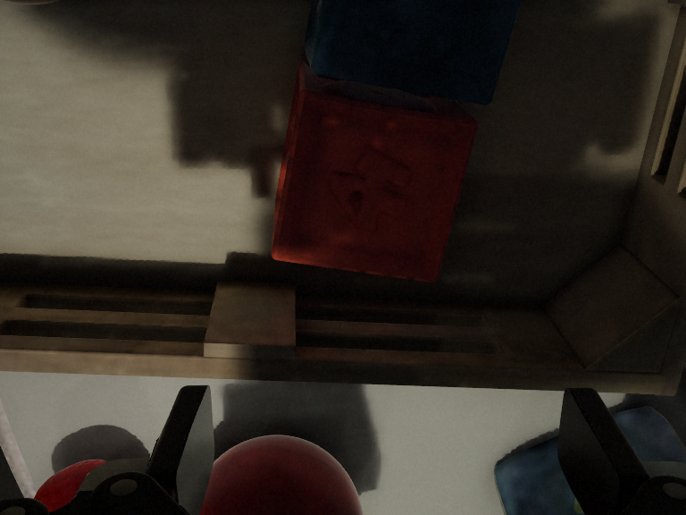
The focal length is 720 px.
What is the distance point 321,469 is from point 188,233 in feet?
0.344

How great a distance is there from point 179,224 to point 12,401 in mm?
108

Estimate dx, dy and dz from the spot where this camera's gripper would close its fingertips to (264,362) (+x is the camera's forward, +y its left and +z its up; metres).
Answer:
(0.052, 0.036, -0.001)

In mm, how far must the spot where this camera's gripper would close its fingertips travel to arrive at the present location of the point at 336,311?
93

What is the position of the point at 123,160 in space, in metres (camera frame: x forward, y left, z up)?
(0.260, 0.079, 0.035)

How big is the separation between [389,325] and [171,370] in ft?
0.264

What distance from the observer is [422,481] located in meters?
0.329

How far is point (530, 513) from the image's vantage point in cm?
29.6

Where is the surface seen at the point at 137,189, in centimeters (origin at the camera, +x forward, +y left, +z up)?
(26.4, 7.5, 2.5)

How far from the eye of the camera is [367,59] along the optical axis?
20.2 centimetres

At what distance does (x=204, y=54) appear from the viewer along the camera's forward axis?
0.810 ft

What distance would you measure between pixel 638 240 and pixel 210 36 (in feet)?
0.565

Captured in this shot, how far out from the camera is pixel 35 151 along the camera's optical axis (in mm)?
256

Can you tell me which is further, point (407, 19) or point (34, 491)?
point (34, 491)

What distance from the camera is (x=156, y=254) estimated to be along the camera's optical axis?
0.901ft

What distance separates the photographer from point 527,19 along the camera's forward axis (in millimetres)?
249

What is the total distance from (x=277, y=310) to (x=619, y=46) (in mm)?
153

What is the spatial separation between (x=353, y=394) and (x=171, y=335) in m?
0.089

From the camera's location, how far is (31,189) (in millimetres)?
262

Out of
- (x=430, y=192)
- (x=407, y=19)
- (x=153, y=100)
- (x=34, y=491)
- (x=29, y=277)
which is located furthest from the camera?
(x=34, y=491)

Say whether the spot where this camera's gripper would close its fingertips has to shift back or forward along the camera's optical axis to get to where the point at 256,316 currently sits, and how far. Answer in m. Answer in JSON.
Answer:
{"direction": "forward", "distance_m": 0.068}

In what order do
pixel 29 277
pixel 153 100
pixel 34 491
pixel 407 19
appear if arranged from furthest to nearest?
pixel 34 491 → pixel 29 277 → pixel 153 100 → pixel 407 19

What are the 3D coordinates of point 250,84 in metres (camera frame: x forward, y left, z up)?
(0.252, 0.032, 0.060)

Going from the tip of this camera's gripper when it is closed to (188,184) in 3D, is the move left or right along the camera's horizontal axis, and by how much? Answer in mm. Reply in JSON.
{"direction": "left", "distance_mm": 67}

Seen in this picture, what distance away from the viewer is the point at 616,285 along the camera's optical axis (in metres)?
0.269

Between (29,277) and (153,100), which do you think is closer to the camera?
(153,100)

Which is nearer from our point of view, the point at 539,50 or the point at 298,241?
the point at 298,241
